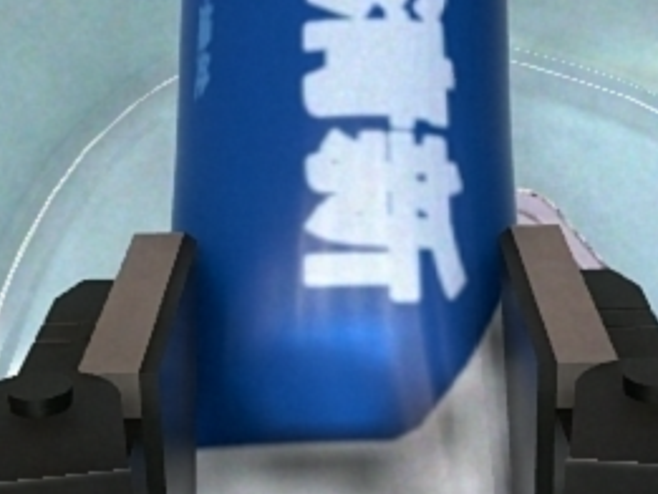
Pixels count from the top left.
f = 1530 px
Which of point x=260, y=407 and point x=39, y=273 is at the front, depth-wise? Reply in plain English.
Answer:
Of point x=260, y=407 and point x=39, y=273, nearest the camera position is point x=260, y=407.
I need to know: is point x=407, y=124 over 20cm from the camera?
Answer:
Nope.
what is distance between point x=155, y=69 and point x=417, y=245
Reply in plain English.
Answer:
The actual distance between point x=155, y=69 and point x=417, y=245 is close to 14.2cm.
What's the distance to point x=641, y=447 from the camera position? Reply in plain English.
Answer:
The depth of point x=641, y=447 is 10.7cm.
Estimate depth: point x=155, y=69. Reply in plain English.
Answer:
The scene depth at point x=155, y=69 is 27.8cm.
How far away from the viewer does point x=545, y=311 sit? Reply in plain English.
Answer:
The picture puts point x=545, y=311 at a depth of 13.3cm.
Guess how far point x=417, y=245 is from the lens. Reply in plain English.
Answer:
The distance from the camera to point x=417, y=245 is 14.6cm.
